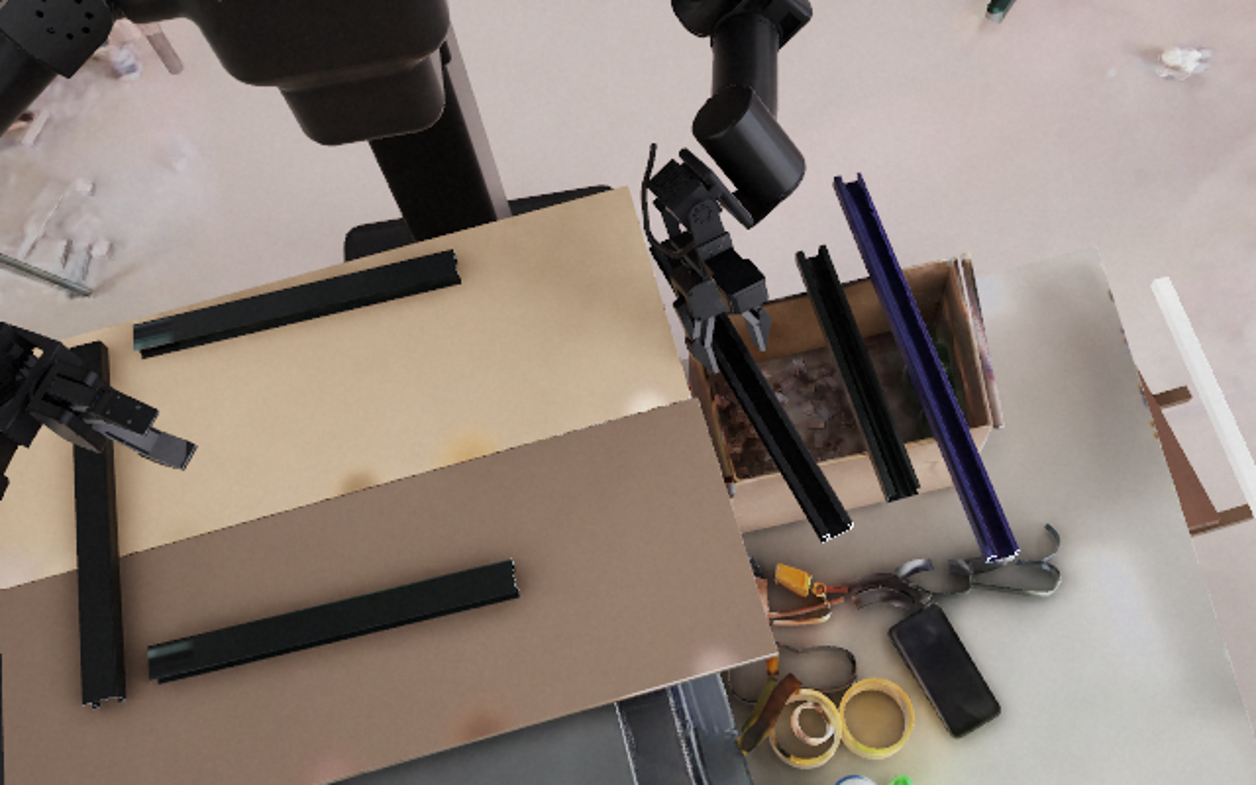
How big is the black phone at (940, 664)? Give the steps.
Real span ≈ 15.1 cm
Endpoints: (910, 615), (978, 727)
Span in pixels = √((978 − 910)² + (727 − 615)²) = 131 px
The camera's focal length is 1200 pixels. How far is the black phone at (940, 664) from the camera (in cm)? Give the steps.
Depth = focal length × real span ÷ span in pixels = 1200 × 15.1 ÷ 131 = 138.3 cm
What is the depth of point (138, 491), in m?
1.394
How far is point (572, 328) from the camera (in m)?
1.434
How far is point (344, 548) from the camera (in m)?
1.343
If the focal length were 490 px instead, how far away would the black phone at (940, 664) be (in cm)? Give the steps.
Depth = focal length × real span ÷ span in pixels = 490 × 15.1 ÷ 131 = 56.5 cm
